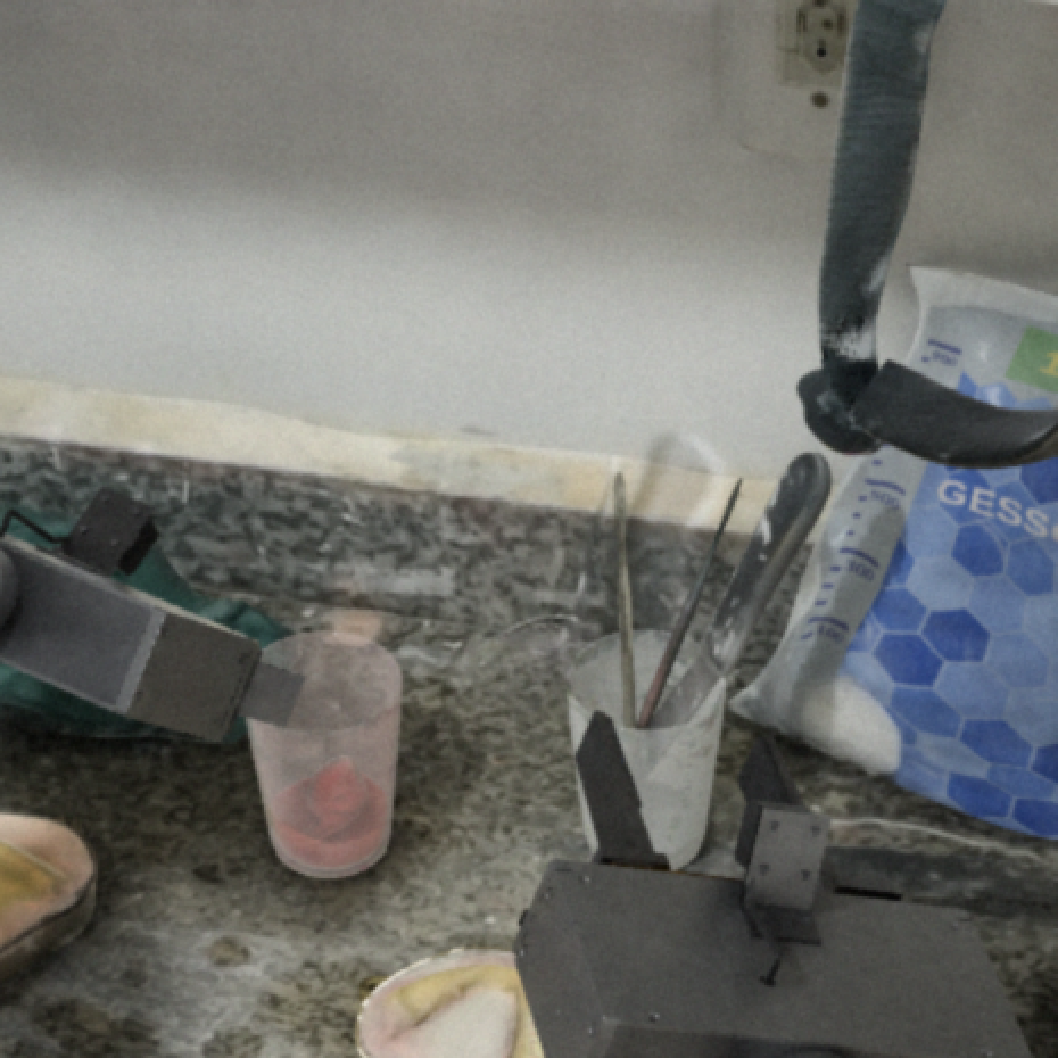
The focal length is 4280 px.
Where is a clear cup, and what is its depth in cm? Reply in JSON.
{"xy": [349, 799], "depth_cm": 185.8}
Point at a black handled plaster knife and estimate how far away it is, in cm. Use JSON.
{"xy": [761, 569], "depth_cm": 182.2}
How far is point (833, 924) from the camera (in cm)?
151.4
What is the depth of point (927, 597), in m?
1.870
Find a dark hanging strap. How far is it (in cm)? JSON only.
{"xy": [849, 276], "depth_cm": 144.9}
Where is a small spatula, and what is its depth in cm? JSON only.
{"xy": [651, 699], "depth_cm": 187.6}
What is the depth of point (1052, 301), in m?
1.837
